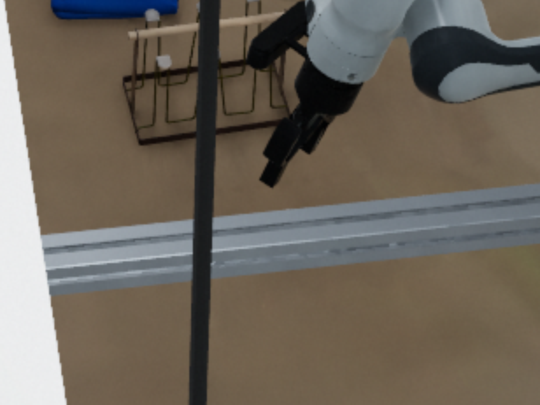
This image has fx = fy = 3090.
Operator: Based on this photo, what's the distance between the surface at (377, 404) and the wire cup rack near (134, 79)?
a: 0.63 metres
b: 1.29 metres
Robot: a
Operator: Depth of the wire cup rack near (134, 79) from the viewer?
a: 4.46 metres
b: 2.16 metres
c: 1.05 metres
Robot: a
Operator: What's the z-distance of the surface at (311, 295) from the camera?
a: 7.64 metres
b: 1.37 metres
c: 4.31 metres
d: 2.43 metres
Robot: c
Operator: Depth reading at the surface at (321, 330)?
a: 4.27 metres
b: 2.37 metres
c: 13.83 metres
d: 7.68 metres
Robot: a
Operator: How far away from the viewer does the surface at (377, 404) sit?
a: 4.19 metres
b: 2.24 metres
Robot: a
